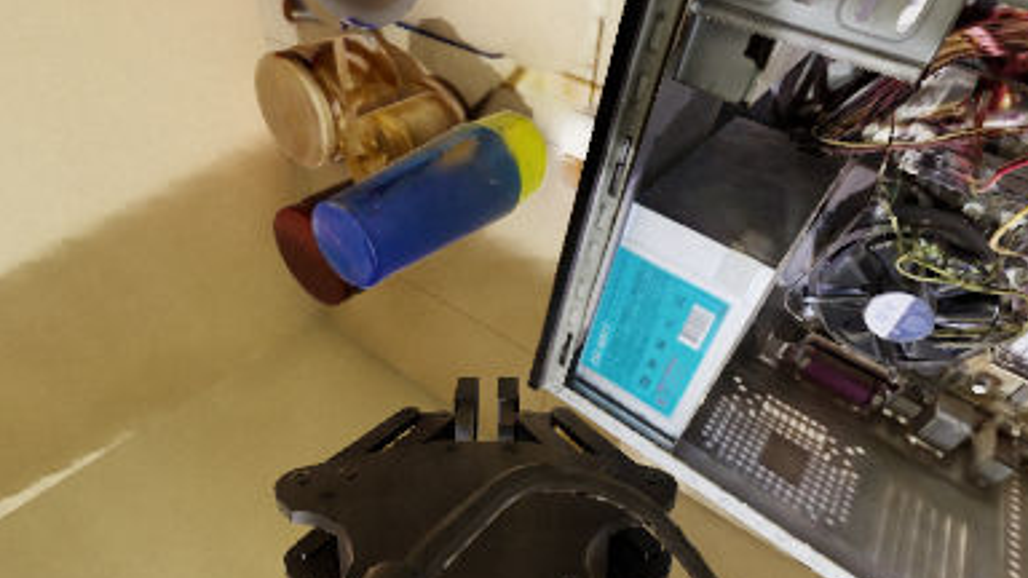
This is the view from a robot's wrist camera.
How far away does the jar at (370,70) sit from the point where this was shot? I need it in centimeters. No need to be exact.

Around 52 centimeters.

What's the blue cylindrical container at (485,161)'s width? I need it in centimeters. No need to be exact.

That'd be about 8 centimeters.

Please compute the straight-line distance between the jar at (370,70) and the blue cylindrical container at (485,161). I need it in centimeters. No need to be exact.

My estimate is 19 centimeters.

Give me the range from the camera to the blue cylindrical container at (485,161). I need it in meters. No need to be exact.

It's roughly 0.42 meters from the lens.

